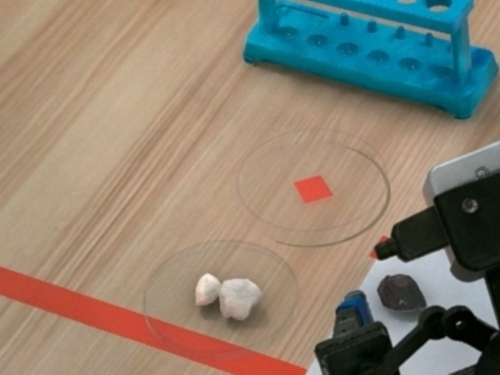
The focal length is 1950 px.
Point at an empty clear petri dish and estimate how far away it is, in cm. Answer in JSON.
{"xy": [350, 174], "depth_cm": 123.0}
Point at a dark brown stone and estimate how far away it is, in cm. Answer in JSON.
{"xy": [397, 286], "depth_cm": 113.1}
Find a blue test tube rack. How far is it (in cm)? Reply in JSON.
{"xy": [400, 66], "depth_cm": 129.1}
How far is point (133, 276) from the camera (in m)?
1.175
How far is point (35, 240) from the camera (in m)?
1.205
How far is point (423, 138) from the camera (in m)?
1.256
